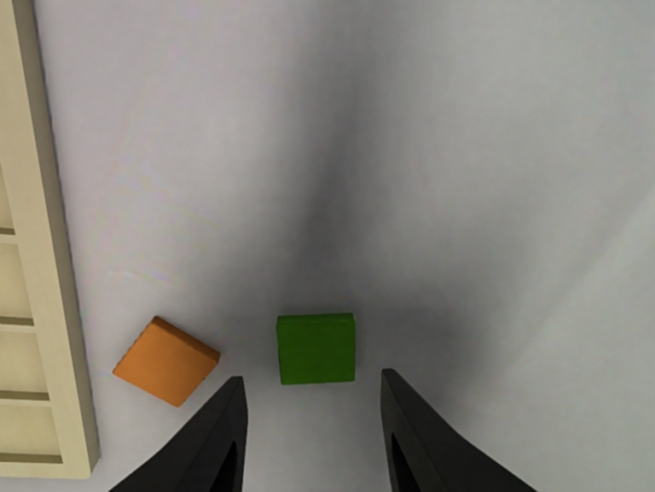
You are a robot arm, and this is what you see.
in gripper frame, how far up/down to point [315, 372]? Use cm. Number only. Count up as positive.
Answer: -2
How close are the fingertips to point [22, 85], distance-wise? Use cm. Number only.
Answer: 10
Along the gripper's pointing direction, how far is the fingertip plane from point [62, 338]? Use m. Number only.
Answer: 0.02
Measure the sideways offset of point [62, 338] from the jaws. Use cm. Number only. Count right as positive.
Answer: -8
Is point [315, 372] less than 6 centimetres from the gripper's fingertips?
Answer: Yes.
